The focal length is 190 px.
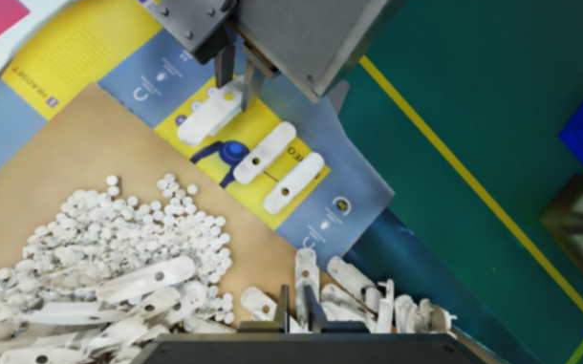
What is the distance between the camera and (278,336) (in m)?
0.096

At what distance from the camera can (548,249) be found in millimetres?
1238

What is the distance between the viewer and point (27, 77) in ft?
0.675

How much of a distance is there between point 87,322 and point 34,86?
0.256 meters

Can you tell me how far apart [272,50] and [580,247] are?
2018 mm

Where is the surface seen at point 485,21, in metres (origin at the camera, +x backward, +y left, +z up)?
(-1.255, -1.197, 0.998)

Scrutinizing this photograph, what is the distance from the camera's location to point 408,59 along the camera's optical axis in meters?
1.157

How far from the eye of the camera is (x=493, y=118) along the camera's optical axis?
1.227m

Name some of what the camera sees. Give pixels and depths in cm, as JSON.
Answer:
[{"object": "white elongated plastic casing", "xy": [69, 316], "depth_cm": 16.9}]

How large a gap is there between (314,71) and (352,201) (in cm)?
18.9

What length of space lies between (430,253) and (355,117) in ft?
3.091

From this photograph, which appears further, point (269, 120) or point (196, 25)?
point (269, 120)

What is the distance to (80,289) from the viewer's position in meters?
0.181

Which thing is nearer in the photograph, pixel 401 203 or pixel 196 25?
pixel 196 25

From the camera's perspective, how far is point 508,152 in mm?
1231

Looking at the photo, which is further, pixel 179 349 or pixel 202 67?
pixel 202 67

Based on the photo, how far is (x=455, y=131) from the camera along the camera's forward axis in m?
1.180

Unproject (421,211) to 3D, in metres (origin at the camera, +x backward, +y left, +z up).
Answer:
(-1.118, -0.730, -0.168)
